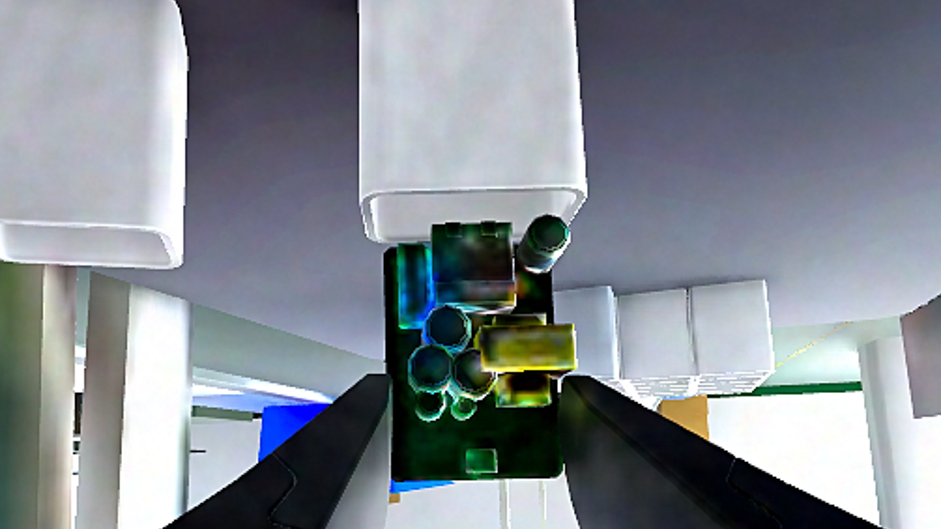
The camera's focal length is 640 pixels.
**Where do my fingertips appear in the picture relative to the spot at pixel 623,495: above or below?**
above

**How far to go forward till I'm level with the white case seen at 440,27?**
1 in

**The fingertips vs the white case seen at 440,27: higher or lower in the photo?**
lower

